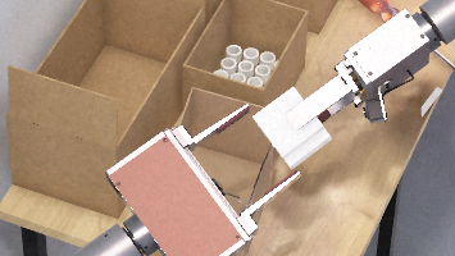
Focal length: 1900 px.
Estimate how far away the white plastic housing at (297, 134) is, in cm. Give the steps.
Physical size ≈ 7.3 cm
Opposite edges: (273, 102), (312, 154)
Size in the image = √((312 − 273)² + (154 − 102)²) = 65 px
Distance = focal length × physical size ÷ size in the image = 1900 × 7.3 ÷ 65 = 213.4 cm
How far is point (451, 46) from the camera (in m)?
2.58
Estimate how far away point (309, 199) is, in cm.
237.8
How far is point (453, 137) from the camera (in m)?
2.91
